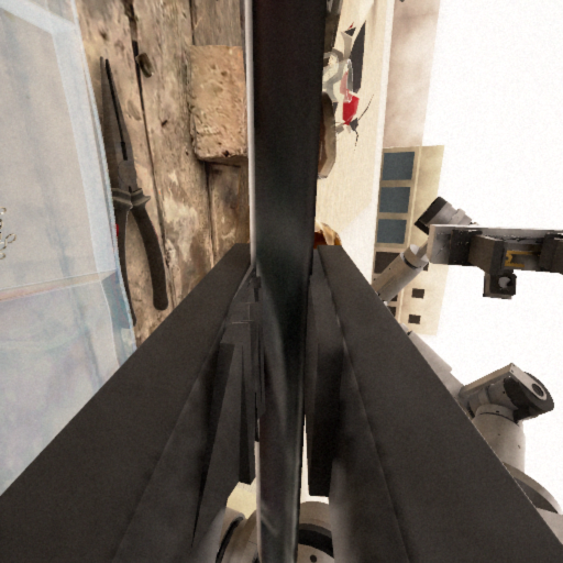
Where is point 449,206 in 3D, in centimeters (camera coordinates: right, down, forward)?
(28.3, -12.7, 50.0)

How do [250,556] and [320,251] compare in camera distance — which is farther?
[250,556]

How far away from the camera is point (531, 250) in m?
0.311

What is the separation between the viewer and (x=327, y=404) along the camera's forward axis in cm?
3.8

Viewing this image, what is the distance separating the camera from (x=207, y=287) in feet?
0.160

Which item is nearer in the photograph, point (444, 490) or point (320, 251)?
point (444, 490)

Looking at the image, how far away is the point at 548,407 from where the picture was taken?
52.8 centimetres

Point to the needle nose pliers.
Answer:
[128, 195]

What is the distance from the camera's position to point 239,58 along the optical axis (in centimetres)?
27.9

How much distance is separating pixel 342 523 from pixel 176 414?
0.024 metres

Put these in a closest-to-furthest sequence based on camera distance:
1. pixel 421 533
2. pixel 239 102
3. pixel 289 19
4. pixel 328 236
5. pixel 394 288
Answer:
1. pixel 421 533
2. pixel 289 19
3. pixel 239 102
4. pixel 328 236
5. pixel 394 288

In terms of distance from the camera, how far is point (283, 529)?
0.082m

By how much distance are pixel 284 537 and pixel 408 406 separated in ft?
0.281

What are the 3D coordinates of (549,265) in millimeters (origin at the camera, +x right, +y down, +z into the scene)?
(255, -15, 281)

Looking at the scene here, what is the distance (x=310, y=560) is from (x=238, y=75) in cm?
51.3

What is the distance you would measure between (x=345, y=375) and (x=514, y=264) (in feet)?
1.210

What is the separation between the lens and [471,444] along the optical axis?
2.1cm

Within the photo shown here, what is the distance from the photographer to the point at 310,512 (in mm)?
391
